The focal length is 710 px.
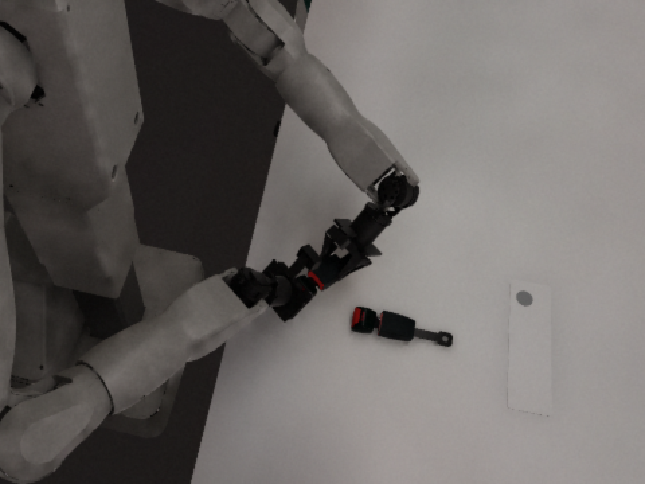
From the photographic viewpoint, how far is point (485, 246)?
1627 millimetres

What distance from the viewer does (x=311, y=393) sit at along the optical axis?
1.411 m

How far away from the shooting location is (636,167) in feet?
5.872

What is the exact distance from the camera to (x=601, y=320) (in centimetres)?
156.5

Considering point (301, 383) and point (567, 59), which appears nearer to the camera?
point (301, 383)

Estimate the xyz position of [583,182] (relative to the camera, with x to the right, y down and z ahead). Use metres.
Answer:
(0.630, -0.144, 1.749)

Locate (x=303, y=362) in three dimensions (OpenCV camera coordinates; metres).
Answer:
(-0.040, 0.244, 1.442)

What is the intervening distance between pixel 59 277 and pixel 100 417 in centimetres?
66.0

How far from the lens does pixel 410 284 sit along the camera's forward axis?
1558 millimetres

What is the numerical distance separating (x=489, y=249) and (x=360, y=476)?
59.4 cm

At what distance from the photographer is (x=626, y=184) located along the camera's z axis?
1759mm

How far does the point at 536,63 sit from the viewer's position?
193.4cm

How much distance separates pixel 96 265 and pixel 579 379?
1.025 m

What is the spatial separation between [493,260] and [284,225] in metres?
0.476

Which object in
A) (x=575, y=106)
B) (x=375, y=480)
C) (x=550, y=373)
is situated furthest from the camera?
(x=575, y=106)

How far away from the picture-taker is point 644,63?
77.77 inches

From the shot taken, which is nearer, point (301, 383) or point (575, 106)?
point (301, 383)
